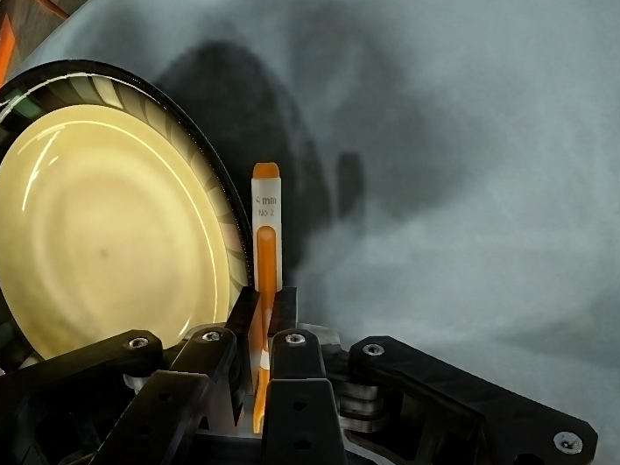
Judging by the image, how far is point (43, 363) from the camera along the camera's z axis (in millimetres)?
59

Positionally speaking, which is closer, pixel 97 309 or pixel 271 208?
pixel 271 208

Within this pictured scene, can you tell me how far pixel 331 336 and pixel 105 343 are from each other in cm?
6.0

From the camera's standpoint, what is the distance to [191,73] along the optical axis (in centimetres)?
15.5

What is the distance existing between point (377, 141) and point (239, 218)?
5.7cm

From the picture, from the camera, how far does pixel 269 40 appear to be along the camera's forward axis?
0.438ft

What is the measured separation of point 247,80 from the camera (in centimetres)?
14.2

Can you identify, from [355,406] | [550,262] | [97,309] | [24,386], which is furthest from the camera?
[97,309]

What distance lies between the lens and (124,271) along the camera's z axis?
0.18 meters

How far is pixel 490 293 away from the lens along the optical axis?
4.47 inches

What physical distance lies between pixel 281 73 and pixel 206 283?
10.7 centimetres

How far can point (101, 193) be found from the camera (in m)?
0.17

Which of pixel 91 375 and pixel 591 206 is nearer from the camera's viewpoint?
pixel 91 375

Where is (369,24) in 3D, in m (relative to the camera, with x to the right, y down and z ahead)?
(0.022, -0.078, 0.113)

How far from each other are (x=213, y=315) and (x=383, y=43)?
14.5 cm

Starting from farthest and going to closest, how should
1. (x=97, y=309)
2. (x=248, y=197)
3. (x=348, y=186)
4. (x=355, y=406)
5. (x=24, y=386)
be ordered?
(x=97, y=309), (x=248, y=197), (x=348, y=186), (x=355, y=406), (x=24, y=386)

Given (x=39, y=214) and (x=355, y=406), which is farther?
(x=39, y=214)

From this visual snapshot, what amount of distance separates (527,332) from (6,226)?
0.914 feet

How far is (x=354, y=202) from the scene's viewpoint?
133mm

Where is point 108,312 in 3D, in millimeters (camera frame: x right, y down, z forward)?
(-122, 49, 183)

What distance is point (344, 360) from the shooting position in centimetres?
8.2

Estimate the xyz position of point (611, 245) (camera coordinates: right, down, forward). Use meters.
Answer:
(0.096, 0.004, 0.081)

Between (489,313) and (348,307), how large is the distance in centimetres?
5.8
